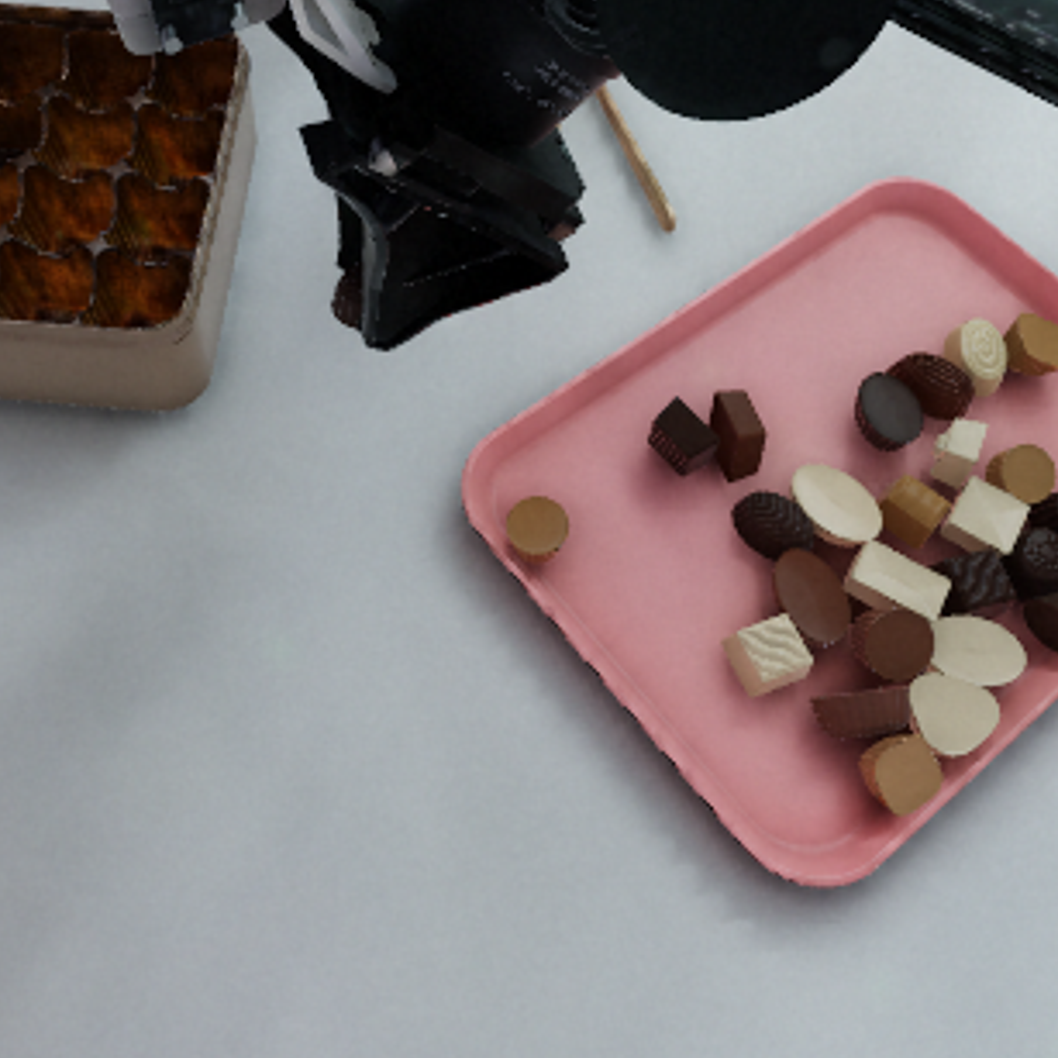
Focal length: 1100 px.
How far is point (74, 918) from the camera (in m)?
0.399
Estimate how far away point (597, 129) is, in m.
0.587
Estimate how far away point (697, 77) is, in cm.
22.1
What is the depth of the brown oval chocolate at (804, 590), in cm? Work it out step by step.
Actual span ≈ 3.9 cm
Edges: (775, 561), (847, 633)
Span in the image = √((847 − 775)² + (633 − 561)²) = 102 px
Depth = focal length × actual span ÷ span in the image = 1100 × 3.9 ÷ 102 = 42.1 cm
